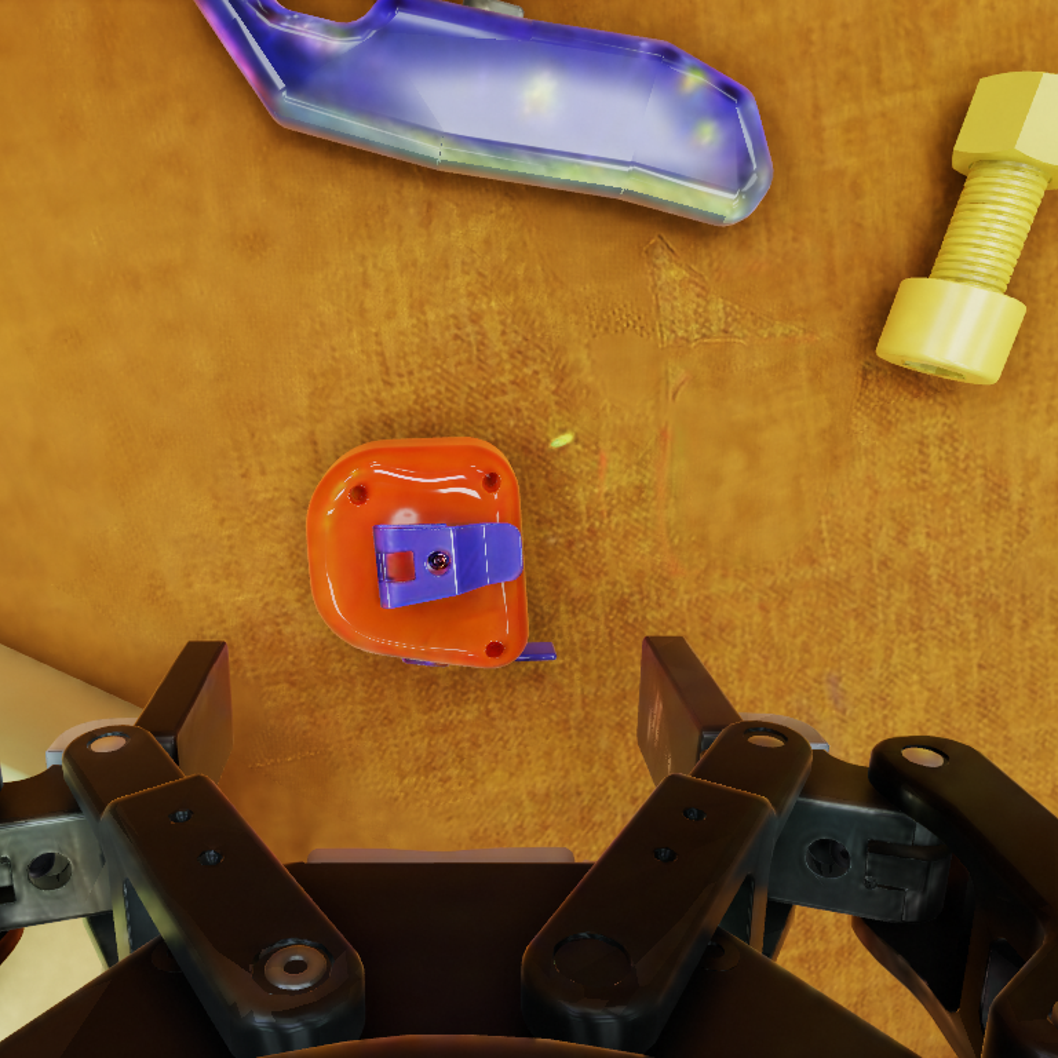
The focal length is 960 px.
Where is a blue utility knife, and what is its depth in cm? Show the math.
Position in the image: (557, 110)
Opposite edges: (216, 35), (767, 144)
Apparent size = √((767 − 216)² + (144 − 35)²) = 562 px
Actual size ≈ 12.8 cm
Distance = focal length × actual size / apparent size = 960 × 12.8 / 562 = 21.9 cm
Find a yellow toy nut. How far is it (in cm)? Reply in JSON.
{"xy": [1031, 104], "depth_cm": 21.2}
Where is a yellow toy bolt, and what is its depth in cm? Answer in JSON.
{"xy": [937, 324], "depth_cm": 22.2}
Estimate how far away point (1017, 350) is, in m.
0.249
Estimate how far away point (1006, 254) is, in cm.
22.3
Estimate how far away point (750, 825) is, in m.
0.101
